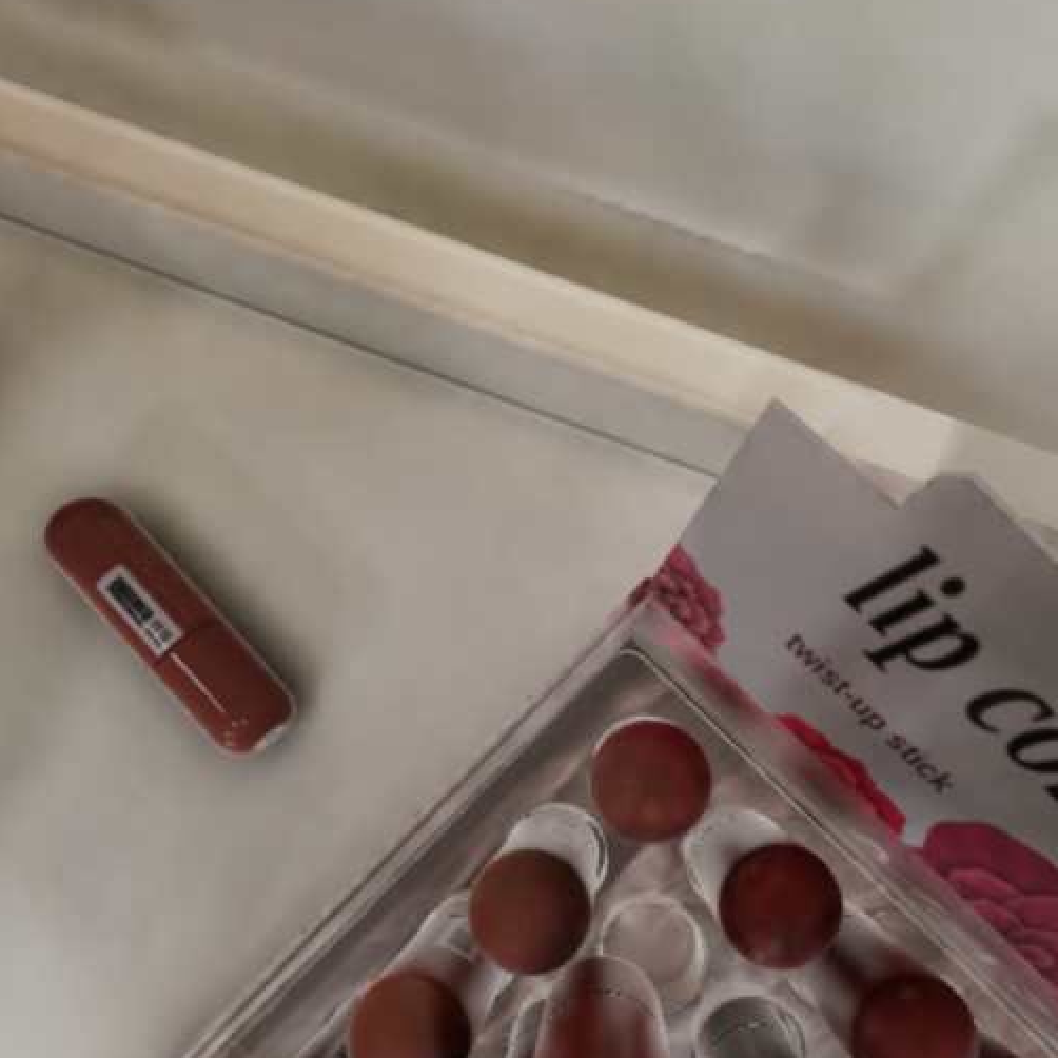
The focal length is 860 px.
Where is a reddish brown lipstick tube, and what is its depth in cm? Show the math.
Position in the image: (247, 704)
Endpoints: (63, 505), (273, 741)
Size in pixels = √((273 − 63)² + (741 − 505)²) = 316 px
True size ≈ 7.8 cm
Depth = focal length × true size ÷ size in pixels = 860 × 7.8 ÷ 316 = 21.2 cm
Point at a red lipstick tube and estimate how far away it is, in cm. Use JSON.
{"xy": [924, 1025], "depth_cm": 14.0}
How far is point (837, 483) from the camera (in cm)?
9.8
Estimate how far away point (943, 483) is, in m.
0.089
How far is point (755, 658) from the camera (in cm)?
12.8
